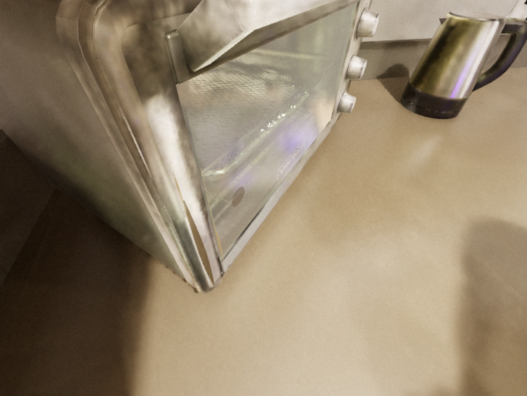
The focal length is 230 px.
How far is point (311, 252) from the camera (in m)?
0.307
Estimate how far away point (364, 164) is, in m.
0.437
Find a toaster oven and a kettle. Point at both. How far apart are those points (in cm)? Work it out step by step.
Toaster oven: at (132, 70), depth ≈ 9.1 cm
Kettle: at (432, 75), depth ≈ 52.1 cm
Difference in the image plane ≈ 46.4 cm
Depth difference = 52.1 − 9.1 = 43.0 cm
Straight-line distance = √(difference in the image plane² + depth difference²) = √(46.4² + 43.0²) = 63.3 cm
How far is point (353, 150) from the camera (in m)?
0.466
